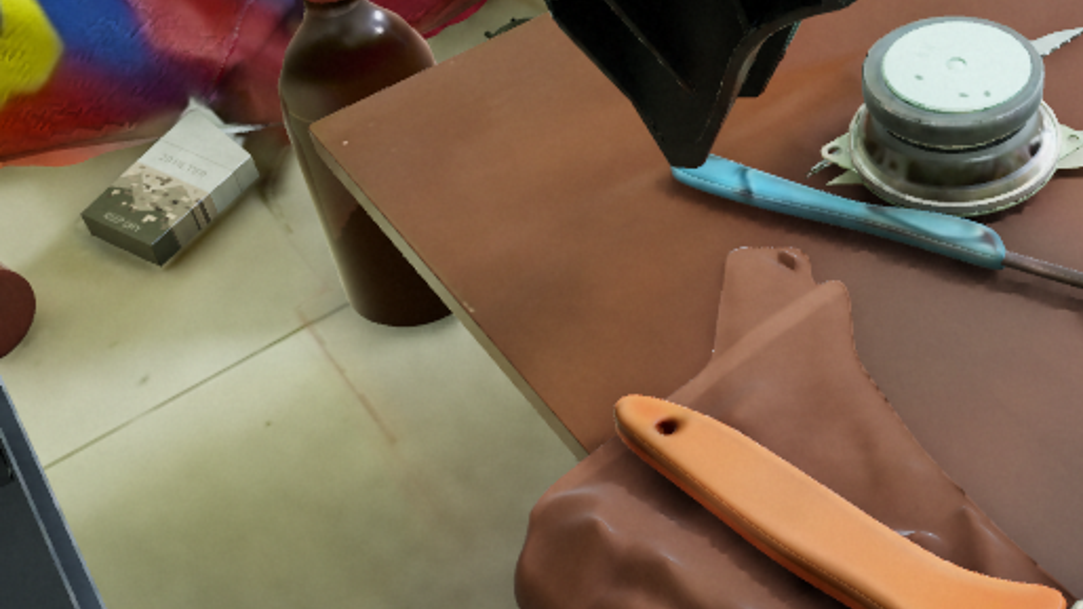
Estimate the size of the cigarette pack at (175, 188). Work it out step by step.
Physical span ≈ 9.2 cm
Edge pixels: (114, 246), (229, 139)
Span in the image = √((229 - 114)² + (246 - 139)²) = 157 px
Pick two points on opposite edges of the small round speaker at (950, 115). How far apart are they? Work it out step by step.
Physical span ≈ 7.5 cm
Edge pixels: (862, 71), (1056, 168)
Span in the image = √((1056 - 862)² + (168 - 71)²) = 217 px
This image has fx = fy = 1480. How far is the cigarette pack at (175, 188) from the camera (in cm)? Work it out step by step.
Depth = focal length · physical span / span in the image = 1480 · 9.2 / 157 = 86.7 cm
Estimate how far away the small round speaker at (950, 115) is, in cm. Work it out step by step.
Depth = focal length · physical span / span in the image = 1480 · 7.5 / 217 = 51.2 cm
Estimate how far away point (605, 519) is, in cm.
41.8
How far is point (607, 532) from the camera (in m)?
0.41
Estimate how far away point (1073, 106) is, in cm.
55.2
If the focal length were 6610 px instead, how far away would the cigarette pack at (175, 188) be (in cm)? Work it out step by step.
Depth = focal length · physical span / span in the image = 6610 · 9.2 / 157 = 387.3 cm
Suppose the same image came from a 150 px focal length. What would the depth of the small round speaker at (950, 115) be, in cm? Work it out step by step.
Depth = focal length · physical span / span in the image = 150 · 7.5 / 217 = 5.2 cm
